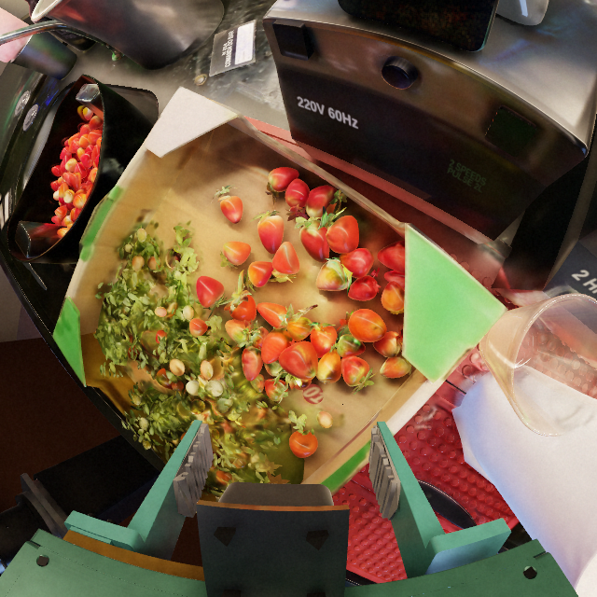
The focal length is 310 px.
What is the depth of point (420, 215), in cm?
25.5
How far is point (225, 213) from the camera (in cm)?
27.6
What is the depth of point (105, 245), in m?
0.29
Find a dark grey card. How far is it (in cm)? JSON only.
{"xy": [236, 48], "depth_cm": 30.5}
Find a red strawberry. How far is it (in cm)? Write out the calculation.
Pixel: (206, 298)
Edge pixels: (197, 279), (217, 300)
Apparent size = sqrt((217 - 197)**2 + (300 - 279)**2) = 29 px
Real size ~ 2.7 cm
Distance = focal length * real size / apparent size = 310 * 2.7 / 29 = 28.9 cm
